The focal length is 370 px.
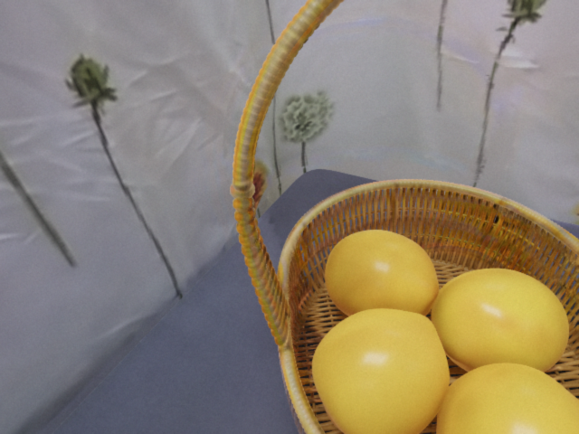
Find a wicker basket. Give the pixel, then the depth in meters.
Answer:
(280, 305), 0.217 meters

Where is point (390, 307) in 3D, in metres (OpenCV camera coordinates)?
(0.070, 0.063, 0.255)

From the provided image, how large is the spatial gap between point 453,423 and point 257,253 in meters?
0.137

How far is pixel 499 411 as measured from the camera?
0.180m

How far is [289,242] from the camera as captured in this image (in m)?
0.280

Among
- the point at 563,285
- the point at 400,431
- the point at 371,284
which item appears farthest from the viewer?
the point at 563,285

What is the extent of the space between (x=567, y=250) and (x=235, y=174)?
25.1 centimetres

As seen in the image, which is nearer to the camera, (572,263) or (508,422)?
(508,422)

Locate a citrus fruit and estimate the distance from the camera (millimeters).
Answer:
(384,363), 197 millimeters

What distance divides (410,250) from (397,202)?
0.086 metres

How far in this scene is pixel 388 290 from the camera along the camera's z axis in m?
0.252

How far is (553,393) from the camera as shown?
181mm

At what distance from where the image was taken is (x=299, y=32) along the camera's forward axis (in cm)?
13.0

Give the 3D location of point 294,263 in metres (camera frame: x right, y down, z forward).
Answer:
(0.004, 0.038, 0.296)

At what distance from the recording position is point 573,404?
0.592ft

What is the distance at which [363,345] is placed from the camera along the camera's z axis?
0.205 metres

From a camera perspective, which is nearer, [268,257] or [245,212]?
[245,212]

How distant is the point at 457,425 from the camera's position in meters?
0.191

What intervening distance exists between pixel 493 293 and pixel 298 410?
142 millimetres
